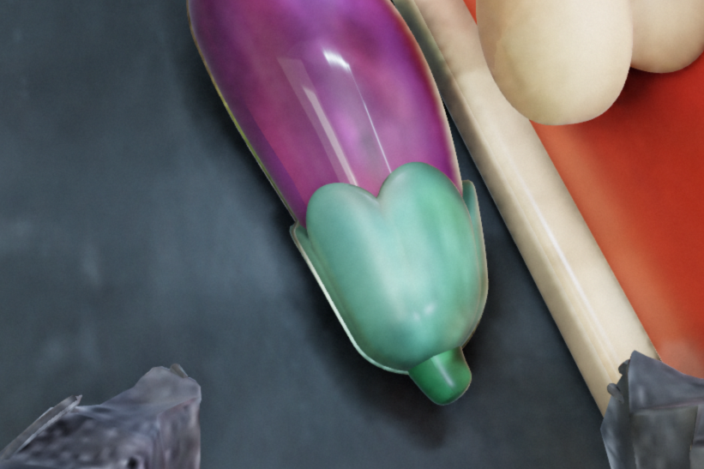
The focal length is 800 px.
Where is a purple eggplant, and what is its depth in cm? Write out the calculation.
Position in the image: (261, 12)
Opposite edges: (279, 196), (445, 111)
Apparent span = sqrt((445 - 279)**2 + (196 - 111)**2) = 186 px
Actual span ~ 2.9 cm
Depth = focal length * actual span / apparent span = 800 * 2.9 / 186 = 12.5 cm
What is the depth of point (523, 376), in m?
0.134
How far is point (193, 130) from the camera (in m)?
0.151
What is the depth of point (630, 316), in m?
0.127
